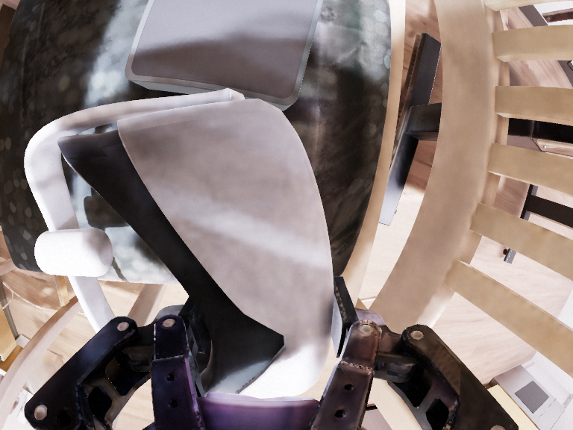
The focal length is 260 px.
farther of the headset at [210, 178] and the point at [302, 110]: the point at [302, 110]
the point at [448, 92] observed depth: 0.17 m
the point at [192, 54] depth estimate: 0.13 m
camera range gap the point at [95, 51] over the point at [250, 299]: 0.05 m
